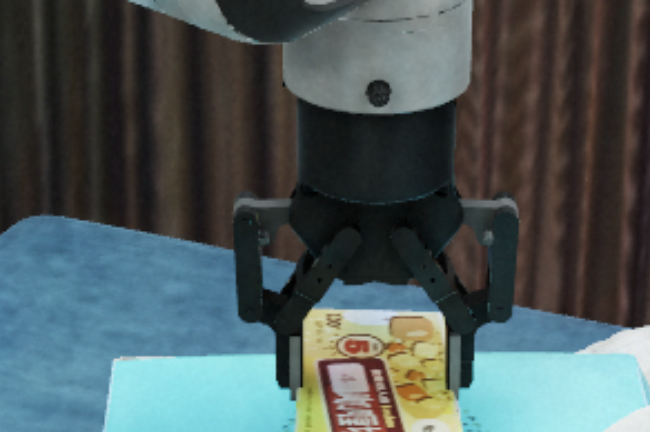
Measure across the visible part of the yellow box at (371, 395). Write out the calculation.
Physical size ≈ 7.7 cm
Endpoints: (296, 395), (454, 395)
Size in the image = 454 - 296 = 158 px
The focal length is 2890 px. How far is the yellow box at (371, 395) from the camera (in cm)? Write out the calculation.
Distance from the camera = focal length * physical size / size in the image = 2890 * 7.7 / 158 = 140.8 cm
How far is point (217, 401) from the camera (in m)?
1.476
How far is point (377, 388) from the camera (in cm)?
142.2
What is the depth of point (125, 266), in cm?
186.4
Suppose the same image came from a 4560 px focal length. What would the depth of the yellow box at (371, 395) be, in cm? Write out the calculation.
Distance from the camera = focal length * physical size / size in the image = 4560 * 7.7 / 158 = 222.2 cm
